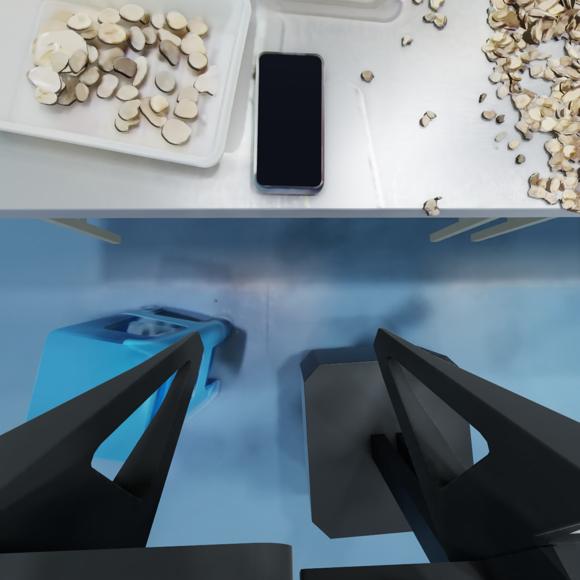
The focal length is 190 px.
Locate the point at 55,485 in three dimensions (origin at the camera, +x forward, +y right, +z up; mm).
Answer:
(42, -51, -43)

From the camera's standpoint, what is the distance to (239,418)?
3.060 ft

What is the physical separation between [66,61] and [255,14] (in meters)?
0.224

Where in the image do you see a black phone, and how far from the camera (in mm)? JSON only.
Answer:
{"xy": [301, 160], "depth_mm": 215}

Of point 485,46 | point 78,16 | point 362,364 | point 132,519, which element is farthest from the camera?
point 362,364

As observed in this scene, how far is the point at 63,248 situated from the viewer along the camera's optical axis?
956 mm

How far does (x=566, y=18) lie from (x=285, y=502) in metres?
1.556

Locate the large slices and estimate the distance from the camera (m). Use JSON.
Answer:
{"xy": [56, 46], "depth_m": 0.212}

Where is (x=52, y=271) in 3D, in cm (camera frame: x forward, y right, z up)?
(94.9, -117.6, 9.3)

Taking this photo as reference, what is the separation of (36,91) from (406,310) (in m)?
1.212

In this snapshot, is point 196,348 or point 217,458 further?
point 217,458

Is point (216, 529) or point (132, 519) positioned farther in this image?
point (216, 529)

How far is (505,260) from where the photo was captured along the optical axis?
1.012 metres

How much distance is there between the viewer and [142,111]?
0.220 meters

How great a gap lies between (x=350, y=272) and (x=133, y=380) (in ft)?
3.285

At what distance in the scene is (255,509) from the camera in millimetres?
912

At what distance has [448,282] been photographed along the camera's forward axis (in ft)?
3.272

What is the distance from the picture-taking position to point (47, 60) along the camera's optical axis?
0.689 ft

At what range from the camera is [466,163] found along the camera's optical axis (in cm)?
23.3
